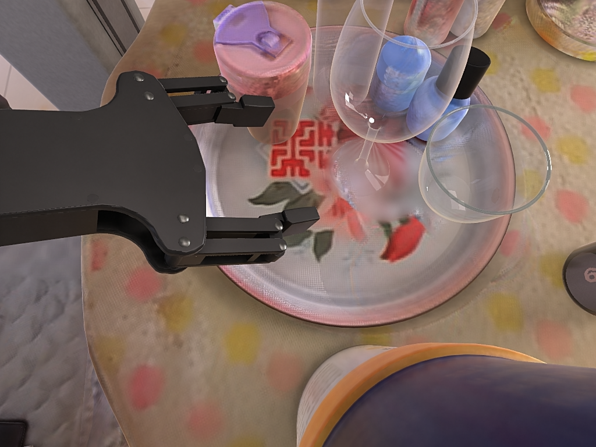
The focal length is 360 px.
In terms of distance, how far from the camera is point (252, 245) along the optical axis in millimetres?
156

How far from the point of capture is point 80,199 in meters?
0.13

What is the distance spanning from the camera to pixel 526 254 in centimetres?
34.6

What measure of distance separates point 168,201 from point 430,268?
0.881 ft

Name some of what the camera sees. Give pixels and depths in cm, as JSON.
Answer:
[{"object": "clear wine glass", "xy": [383, 51], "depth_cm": 18.5}, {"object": "clear glass container", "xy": [482, 145], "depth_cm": 33.8}]

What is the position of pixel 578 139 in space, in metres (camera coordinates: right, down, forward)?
(0.300, -0.089, 0.384)

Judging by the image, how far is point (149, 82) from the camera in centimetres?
16.1

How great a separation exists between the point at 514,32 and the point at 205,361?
1.648 feet

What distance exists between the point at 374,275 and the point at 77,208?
264mm

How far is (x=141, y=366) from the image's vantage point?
0.32m

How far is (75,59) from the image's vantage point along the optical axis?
21.27 inches

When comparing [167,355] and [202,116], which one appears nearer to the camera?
[202,116]

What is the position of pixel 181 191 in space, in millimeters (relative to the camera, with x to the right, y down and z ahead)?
(-47, -13, 146)

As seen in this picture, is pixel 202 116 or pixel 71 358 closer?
pixel 202 116

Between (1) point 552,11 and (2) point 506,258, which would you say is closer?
(2) point 506,258

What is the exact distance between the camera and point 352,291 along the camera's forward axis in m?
0.33

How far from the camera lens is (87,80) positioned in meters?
0.58

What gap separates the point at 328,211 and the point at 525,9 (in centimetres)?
36.4
